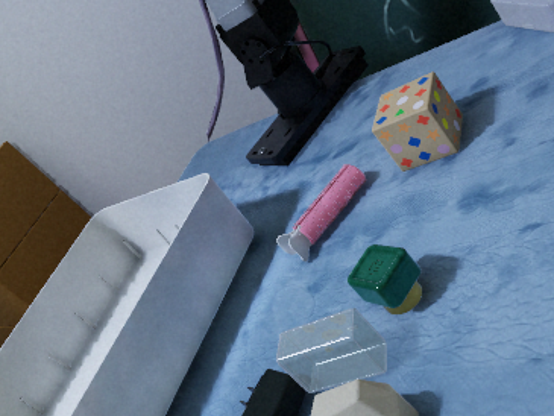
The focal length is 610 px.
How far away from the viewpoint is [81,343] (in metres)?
0.750

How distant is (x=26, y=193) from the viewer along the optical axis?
6.813ft

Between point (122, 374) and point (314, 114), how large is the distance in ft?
1.304

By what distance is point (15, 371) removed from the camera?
0.687m

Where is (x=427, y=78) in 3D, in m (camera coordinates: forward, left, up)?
(0.568, -0.134, 0.117)

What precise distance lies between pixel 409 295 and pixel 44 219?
1.891m

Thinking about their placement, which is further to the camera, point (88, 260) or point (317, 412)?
point (88, 260)

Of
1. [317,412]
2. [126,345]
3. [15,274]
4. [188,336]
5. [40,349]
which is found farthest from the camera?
[15,274]

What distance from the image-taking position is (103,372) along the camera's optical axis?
507 mm

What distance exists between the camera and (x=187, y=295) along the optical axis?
589mm

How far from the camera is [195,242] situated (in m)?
0.607

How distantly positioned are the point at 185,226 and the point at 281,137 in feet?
0.704

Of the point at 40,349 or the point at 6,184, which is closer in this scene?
the point at 40,349

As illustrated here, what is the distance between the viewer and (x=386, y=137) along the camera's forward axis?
56.7cm

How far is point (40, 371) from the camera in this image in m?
0.707

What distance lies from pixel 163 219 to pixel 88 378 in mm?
208

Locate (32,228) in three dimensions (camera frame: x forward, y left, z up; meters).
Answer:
(2.072, 0.855, -0.072)
